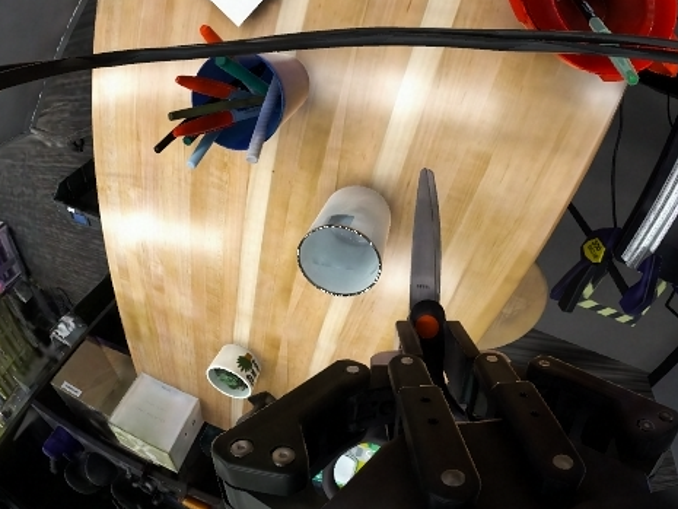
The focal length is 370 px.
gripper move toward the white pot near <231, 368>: Left 22 cm; down 21 cm; forward 32 cm
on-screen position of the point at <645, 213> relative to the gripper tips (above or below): Above
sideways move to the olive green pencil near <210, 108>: Left 14 cm
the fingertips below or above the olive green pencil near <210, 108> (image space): Below
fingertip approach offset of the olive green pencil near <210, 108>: 11 cm
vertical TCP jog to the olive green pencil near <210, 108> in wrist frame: Up 13 cm
